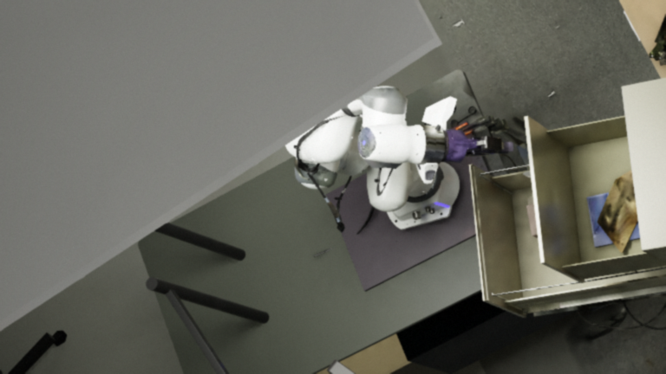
> Compare the depth of the surface at (620, 367) and the surface at (592, 268); which is closer to the camera?
the surface at (592, 268)
> Would you say the surface at (659, 285) sits under 2 m away from the camera? Answer yes or no.
no
> Which object, the surface at (645, 234) or the surface at (525, 285), has more distance to the camera?
the surface at (525, 285)
